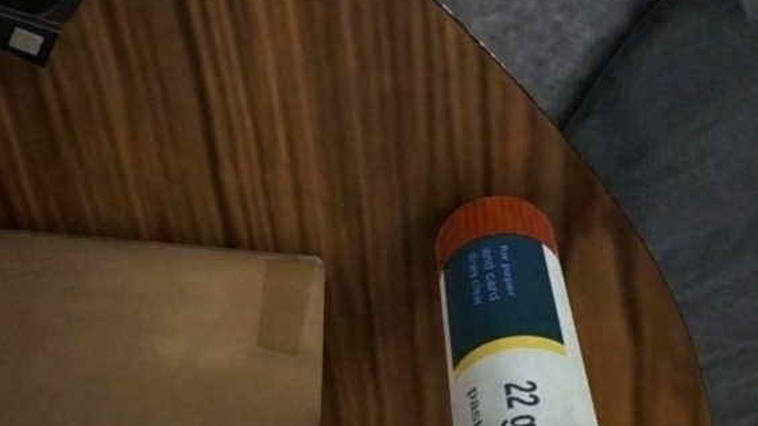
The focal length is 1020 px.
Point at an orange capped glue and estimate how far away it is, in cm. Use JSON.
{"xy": [538, 409], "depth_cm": 18.0}
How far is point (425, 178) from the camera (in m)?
0.239
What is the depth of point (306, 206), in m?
0.244
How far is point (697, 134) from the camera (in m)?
0.712
